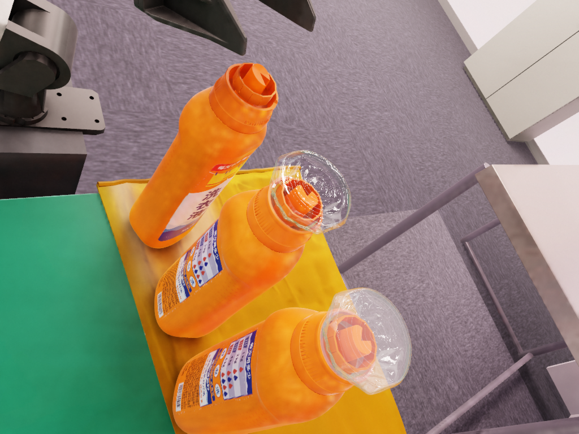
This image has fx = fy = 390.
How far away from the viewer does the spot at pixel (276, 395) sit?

270 millimeters

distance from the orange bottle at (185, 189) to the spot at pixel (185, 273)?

83 millimeters

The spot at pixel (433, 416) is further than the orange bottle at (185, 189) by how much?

1246 millimeters

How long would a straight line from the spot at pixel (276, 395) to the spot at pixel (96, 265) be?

296 millimeters

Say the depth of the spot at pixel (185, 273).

390 millimeters

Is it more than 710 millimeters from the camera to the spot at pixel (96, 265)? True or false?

false

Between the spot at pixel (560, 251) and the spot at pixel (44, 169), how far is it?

1254 millimeters

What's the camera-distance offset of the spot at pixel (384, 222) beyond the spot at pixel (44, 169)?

1529 millimeters

